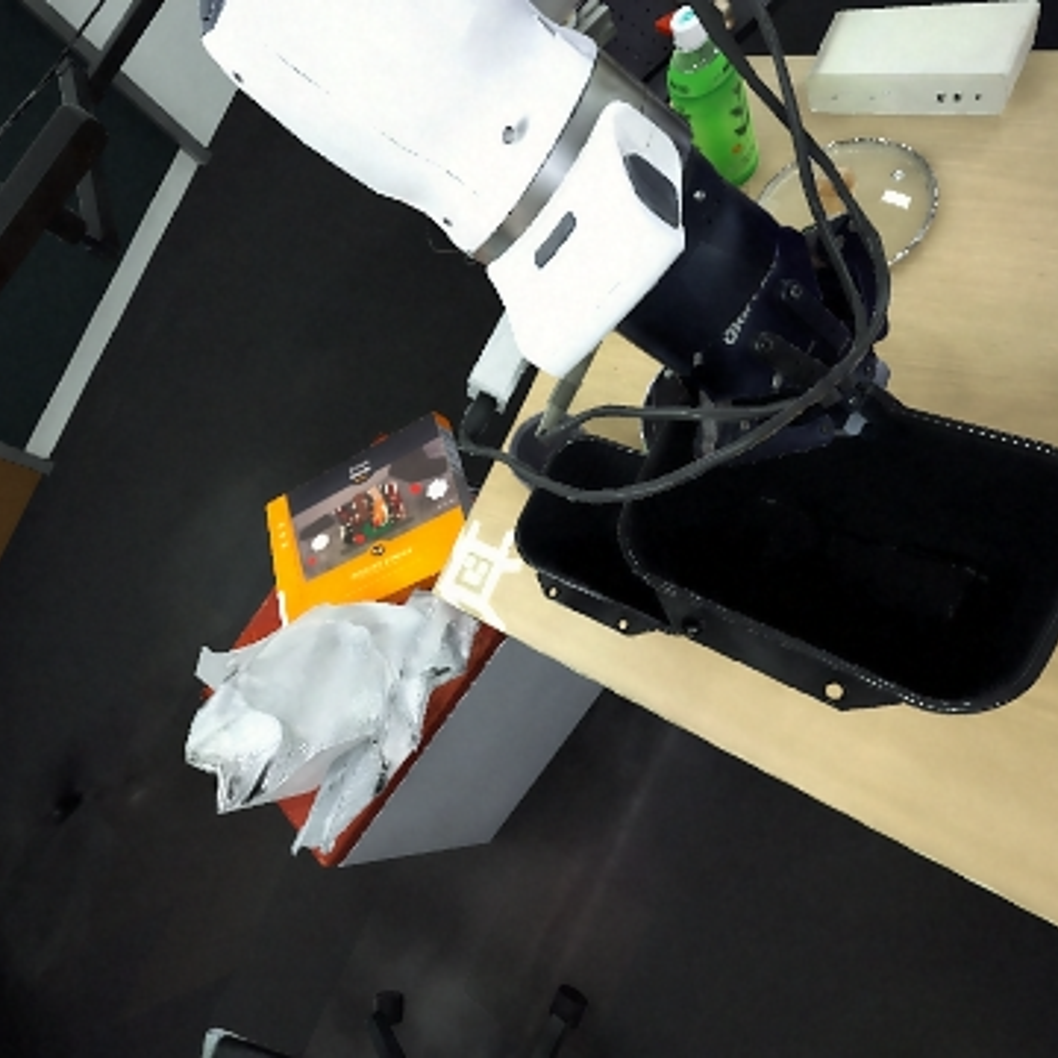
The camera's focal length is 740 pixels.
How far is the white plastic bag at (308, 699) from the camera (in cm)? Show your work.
Physical size ≈ 31.6 cm
Endpoints: (238, 807), (372, 603)
Apparent size = √((372 - 238)² + (807 - 603)²) = 244 px
Depth = focal length · physical size / apparent size = 740 · 31.6 / 244 = 95.8 cm
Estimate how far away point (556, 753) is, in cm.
150.8
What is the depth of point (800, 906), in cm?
123.1
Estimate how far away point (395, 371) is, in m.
2.028
